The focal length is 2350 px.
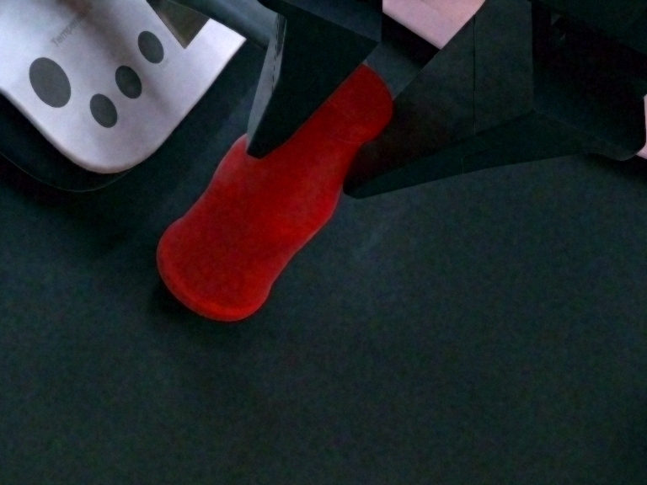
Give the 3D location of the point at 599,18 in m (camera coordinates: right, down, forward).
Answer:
(0.055, -0.045, 0.468)

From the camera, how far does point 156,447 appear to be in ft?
1.823

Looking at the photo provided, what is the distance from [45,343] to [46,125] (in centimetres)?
5.2

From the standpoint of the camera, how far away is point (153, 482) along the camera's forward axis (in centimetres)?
54.9

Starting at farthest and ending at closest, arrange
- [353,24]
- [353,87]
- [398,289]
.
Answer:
[398,289] → [353,87] → [353,24]

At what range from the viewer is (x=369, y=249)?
24.96 inches

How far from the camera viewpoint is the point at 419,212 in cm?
65.3

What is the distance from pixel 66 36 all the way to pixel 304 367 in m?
0.103

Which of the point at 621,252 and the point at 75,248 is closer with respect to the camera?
the point at 75,248

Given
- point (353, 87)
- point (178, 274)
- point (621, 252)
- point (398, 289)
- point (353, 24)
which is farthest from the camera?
point (621, 252)

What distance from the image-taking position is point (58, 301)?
0.567 metres

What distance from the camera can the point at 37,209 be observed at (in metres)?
0.582

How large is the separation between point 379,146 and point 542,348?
0.421 ft

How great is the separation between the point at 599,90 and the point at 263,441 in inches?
5.15

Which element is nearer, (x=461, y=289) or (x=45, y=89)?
(x=45, y=89)

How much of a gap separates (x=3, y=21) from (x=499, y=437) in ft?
0.555

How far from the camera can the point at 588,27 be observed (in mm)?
486

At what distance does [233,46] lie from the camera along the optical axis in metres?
0.622

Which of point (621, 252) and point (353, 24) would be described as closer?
point (353, 24)

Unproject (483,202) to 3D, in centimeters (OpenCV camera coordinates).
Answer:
(4.6, -1.1, 67.0)

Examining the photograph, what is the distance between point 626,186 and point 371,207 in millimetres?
101

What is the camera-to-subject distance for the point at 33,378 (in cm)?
54.9

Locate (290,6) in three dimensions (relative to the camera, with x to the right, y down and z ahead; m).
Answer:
(-0.007, -0.047, 0.468)
